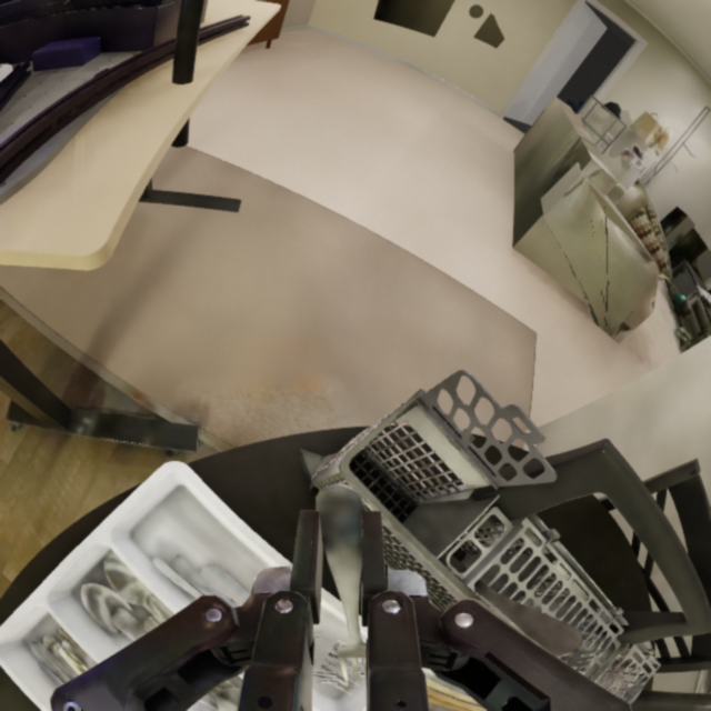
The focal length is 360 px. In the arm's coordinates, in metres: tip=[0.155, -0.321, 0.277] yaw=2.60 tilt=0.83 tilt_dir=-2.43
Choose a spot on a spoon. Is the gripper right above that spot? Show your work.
Spoon: at (134, 627)
Going straight down, the gripper lands at: (273, 528)
Gap right in the image ≈ -0.125 m
Gap up in the image ≈ -0.112 m
Image right, in the arm's axes = (cos(yaw), sin(yaw)) = (cos(2.60), sin(2.60)) = (-0.857, 0.516)
Image up, in the arm's axes = (-sin(yaw), cos(yaw)) = (-0.516, -0.857)
Move = gap right × image right + gap up × image up = -0.125 × (-0.857, 0.516) + (-0.112) × (-0.516, -0.857) = (0.165, 0.031) m
Target = tip + move = (0.155, -0.321) + (0.165, 0.031) = (0.320, -0.290) m
Length of the move = √(0.165² + 0.031²) = 0.168 m
Lined up (within 0.02 m)? 0.168 ≥ 0.02, so no
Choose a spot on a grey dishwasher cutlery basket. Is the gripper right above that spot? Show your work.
Grey dishwasher cutlery basket: at (472, 504)
Going straight down, the gripper lands at: (273, 528)
Gap right in the image ≈ 0.136 m
Gap up in the image ≈ 0.016 m
Image right, in the arm's axes = (cos(yaw), sin(yaw)) = (cos(2.60), sin(2.60)) = (-0.857, 0.516)
Image up, in the arm's axes = (-sin(yaw), cos(yaw)) = (-0.516, -0.857)
Move = gap right × image right + gap up × image up = 0.136 × (-0.857, 0.516) + 0.016 × (-0.516, -0.857) = (-0.125, 0.056) m
Target = tip + move = (0.155, -0.321) + (-0.125, 0.056) = (0.030, -0.265) m
Length of the move = √((-0.125)² + 0.056²) = 0.137 m
Lined up (within 0.02 m)? 0.137 ≥ 0.02, so no
